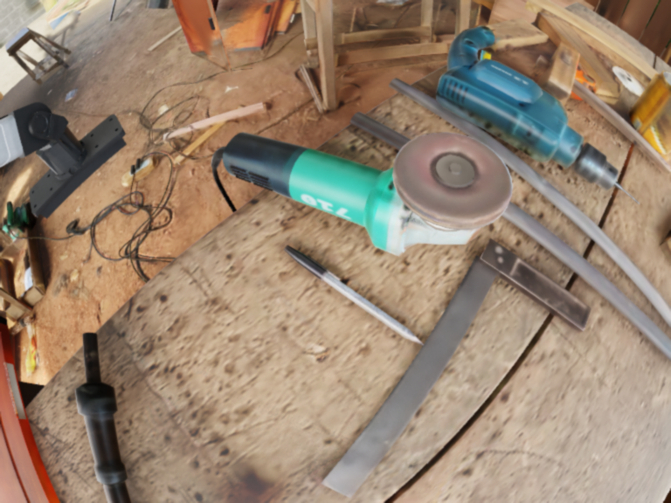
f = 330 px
Operator: Is the long grey strip at pixel (580, 270) farther from the camera than the brown wooden block at pixel (561, 74), or is it the other way around?
Robot: Of the two, the long grey strip at pixel (580, 270) and the brown wooden block at pixel (561, 74), the farther is the brown wooden block.
Operator: What's the 3D distance the long grey strip at pixel (580, 270) to the surface at (163, 318)?
Robot: As the crow flies, the long grey strip at pixel (580, 270) to the surface at (163, 318) is 440 millimeters.
Operator: What distance separates the try square at pixel (446, 328) from the camera?
Robot: From the lens, the try square at pixel (446, 328) is about 278 millimeters away.
Operator: How much distance separates the camera from the blue electric drill at pixel (529, 120)?
Robot: From the lens, the blue electric drill at pixel (529, 120) is about 313 millimeters away.
